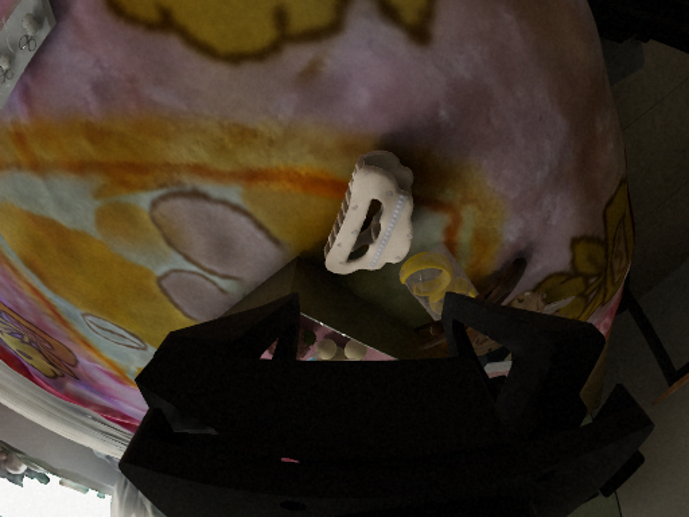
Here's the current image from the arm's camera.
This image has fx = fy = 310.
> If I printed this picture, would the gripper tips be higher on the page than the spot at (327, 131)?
no
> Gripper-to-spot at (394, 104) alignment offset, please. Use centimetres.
right 1.1 cm and up 8.8 cm
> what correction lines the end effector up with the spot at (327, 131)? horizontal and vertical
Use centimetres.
left 2.1 cm and up 7.4 cm
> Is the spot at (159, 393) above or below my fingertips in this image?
below
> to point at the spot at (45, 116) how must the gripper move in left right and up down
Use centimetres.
left 19.1 cm and up 10.8 cm
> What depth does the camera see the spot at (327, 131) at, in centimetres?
approximately 14.6 cm
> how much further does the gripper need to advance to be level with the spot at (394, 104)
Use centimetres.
approximately 3.0 cm
